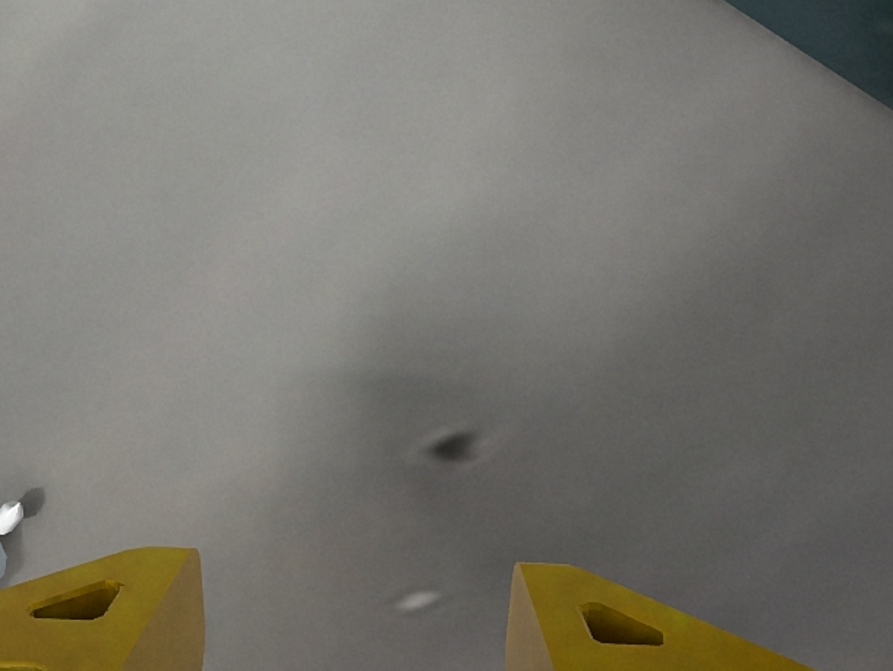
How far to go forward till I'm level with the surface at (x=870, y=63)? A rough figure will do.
5 centimeters.
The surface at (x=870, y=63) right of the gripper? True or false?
True.
